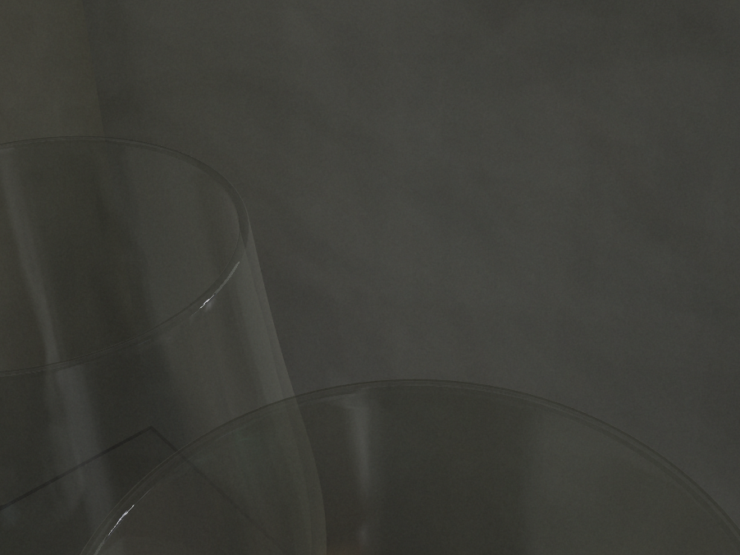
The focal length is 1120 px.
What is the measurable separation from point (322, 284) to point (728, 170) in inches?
3.79

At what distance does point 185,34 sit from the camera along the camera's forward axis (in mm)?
212

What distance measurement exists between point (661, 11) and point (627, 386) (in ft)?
0.18

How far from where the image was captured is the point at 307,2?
17.9cm

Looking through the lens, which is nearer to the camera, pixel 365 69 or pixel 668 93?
pixel 668 93

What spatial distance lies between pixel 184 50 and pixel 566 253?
0.312 ft

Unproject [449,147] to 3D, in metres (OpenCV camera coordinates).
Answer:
(0.012, -0.019, 0.166)

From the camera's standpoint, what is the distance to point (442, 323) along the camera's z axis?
186mm

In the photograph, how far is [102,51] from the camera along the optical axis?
242mm

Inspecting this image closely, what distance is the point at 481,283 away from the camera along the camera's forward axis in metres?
0.17

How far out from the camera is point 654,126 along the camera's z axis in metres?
0.14

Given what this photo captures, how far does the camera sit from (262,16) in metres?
0.19

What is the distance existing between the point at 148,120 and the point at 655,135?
0.432 feet

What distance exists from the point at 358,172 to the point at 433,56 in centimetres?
3.2

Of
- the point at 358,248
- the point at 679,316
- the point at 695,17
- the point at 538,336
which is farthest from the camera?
the point at 358,248

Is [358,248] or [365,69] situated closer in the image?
[365,69]

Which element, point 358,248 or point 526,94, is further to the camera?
point 358,248

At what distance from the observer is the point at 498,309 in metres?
0.17

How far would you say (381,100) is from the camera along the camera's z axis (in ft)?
0.57

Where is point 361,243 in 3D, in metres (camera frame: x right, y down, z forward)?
(-0.001, -0.006, 0.195)

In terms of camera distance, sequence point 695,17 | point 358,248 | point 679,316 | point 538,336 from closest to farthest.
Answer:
point 695,17 < point 679,316 < point 538,336 < point 358,248

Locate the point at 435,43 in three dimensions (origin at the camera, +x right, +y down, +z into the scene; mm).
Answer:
(9, -33, 160)

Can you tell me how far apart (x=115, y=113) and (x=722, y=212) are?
15.5 cm
